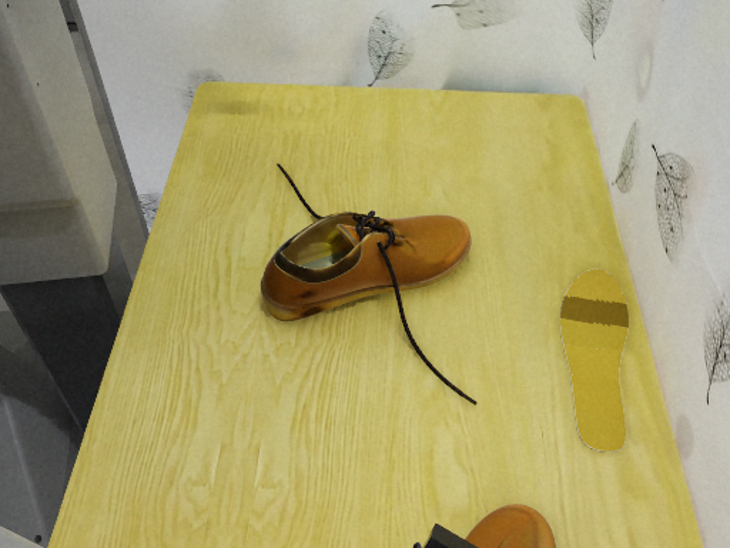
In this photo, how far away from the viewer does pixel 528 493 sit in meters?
0.69

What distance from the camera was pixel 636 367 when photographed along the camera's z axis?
79.0 centimetres

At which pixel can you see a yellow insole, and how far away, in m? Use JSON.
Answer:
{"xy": [596, 310], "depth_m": 0.838}

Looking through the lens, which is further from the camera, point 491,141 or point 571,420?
point 491,141

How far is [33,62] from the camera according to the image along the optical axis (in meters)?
0.66

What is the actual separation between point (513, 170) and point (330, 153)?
0.853ft

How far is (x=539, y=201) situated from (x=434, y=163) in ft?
0.52

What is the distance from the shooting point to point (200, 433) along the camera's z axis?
734 mm

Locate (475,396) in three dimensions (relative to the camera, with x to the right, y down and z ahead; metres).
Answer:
(0.118, 0.130, 0.765)

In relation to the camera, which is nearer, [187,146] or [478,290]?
[478,290]

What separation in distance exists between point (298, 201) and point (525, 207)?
0.30 metres

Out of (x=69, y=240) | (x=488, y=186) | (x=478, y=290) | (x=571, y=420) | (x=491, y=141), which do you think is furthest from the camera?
(x=491, y=141)

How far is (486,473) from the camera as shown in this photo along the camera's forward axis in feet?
2.32

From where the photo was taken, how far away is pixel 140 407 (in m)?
0.75

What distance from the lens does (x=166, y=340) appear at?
809 millimetres

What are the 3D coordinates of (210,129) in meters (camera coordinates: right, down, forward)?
(-0.225, -0.211, 1.057)

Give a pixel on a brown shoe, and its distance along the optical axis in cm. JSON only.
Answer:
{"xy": [429, 251], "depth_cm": 83.7}

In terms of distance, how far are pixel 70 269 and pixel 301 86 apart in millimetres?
480

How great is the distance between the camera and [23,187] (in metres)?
0.72
